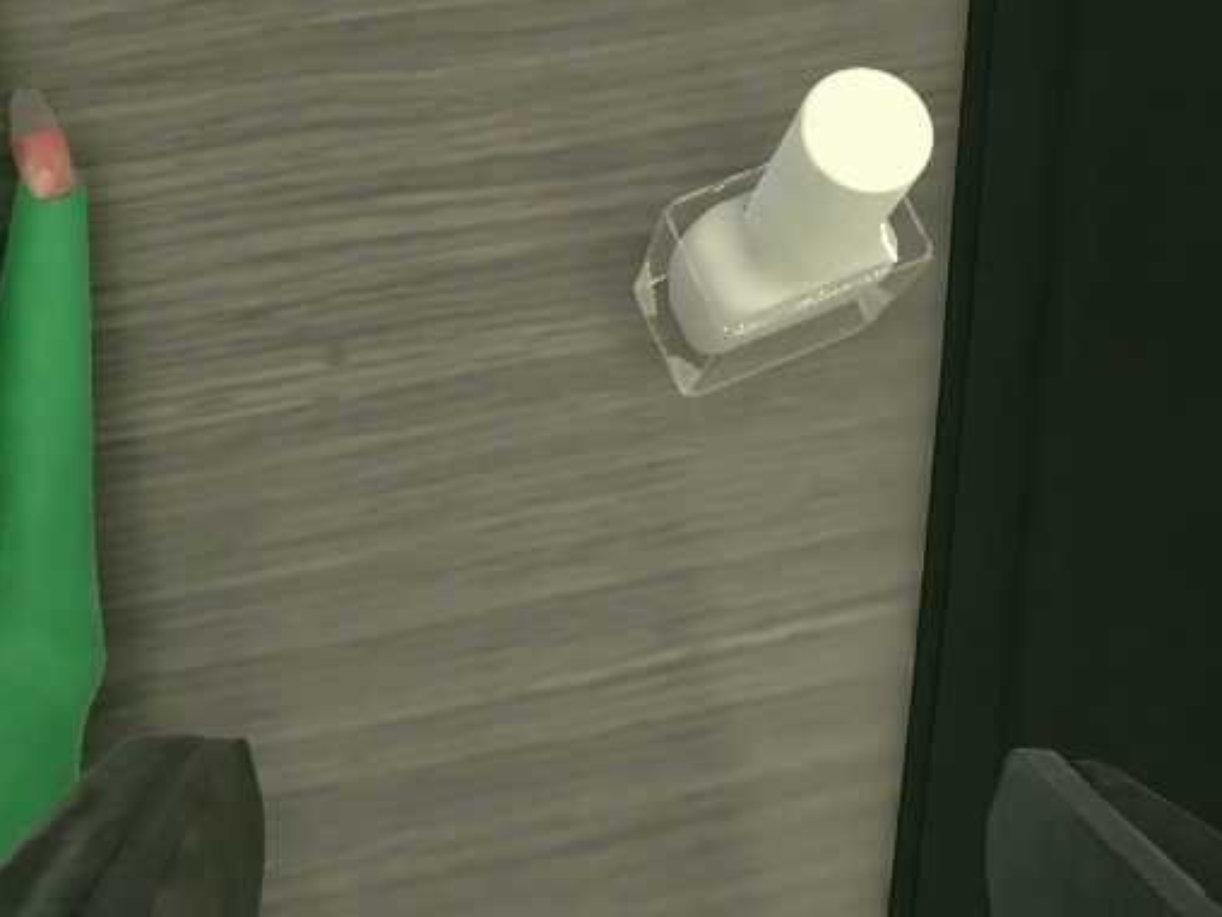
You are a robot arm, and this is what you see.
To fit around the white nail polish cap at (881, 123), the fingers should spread 15 mm.
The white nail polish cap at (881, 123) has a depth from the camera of 212 mm.
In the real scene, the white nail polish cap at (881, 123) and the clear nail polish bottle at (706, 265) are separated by 36 mm, point to point.
